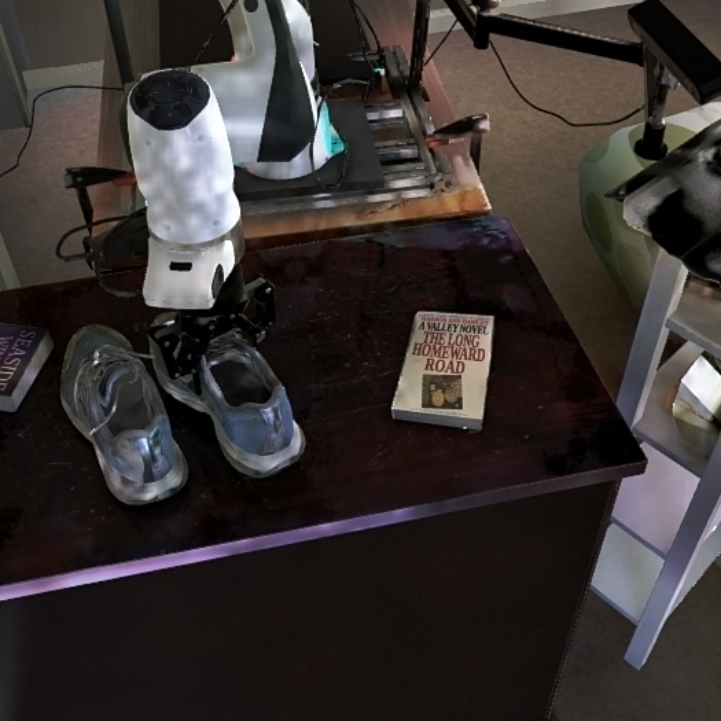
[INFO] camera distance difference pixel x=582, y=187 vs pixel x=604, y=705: 696 millimetres
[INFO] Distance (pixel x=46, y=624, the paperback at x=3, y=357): 333 millimetres
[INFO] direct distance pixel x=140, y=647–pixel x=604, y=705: 921 millimetres
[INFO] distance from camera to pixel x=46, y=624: 1018 millimetres
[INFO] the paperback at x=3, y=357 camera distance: 1141 millimetres
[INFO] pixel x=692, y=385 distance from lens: 1226 millimetres
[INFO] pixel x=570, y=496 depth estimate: 1072 millimetres
